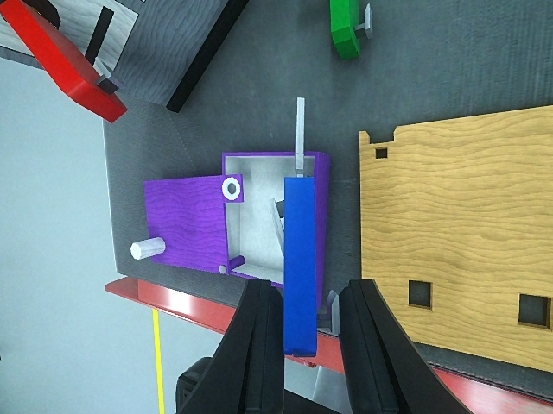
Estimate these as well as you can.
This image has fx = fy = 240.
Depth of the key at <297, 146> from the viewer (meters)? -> 0.11 meters.
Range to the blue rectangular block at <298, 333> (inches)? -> About 3 inches from the camera.
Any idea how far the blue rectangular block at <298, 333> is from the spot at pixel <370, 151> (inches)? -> Roughly 5 inches.
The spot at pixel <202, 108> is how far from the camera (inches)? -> Roughly 10 inches from the viewpoint.
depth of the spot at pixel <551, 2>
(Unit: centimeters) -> 12 centimeters from the camera.
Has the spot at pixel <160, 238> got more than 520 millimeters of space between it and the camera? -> no
